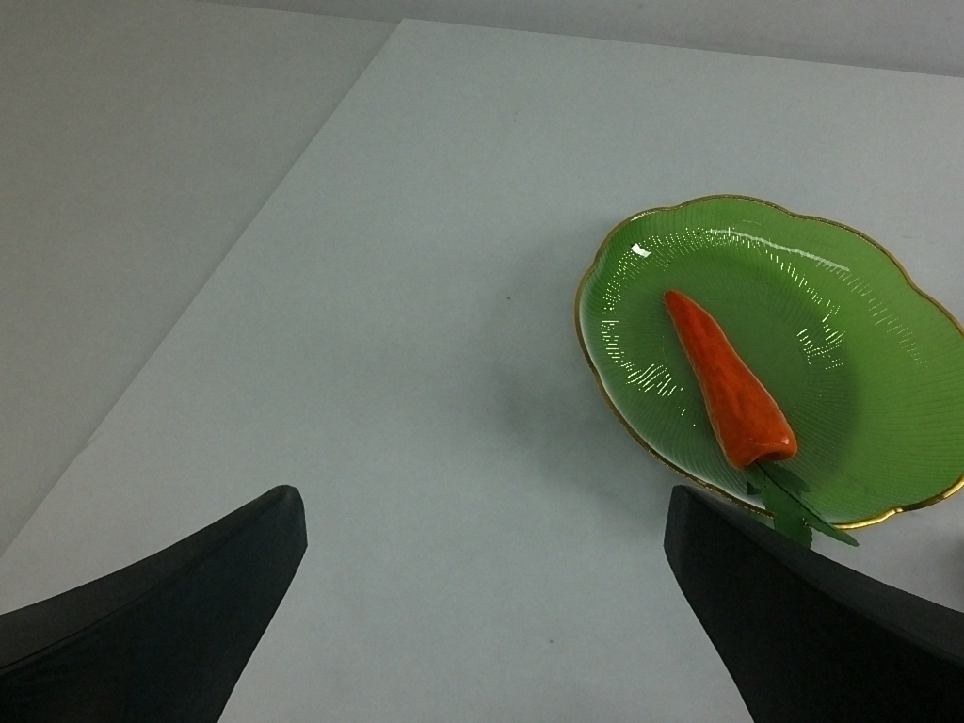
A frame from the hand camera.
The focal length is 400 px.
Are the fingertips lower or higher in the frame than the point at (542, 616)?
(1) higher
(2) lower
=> (1)
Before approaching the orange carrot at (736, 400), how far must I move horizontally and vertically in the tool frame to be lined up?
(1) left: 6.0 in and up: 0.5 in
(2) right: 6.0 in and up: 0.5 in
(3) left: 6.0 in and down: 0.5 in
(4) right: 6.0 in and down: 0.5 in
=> (4)
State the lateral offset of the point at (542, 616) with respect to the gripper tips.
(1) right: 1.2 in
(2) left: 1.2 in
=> (1)
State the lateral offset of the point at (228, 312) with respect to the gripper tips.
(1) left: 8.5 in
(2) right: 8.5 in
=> (1)
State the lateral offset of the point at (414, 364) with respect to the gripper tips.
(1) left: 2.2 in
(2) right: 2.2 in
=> (1)
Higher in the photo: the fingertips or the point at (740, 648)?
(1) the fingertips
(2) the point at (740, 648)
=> (1)
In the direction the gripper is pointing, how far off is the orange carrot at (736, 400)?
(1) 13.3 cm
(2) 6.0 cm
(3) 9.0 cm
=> (1)
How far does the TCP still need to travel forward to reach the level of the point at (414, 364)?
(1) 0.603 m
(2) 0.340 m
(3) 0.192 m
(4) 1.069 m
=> (3)
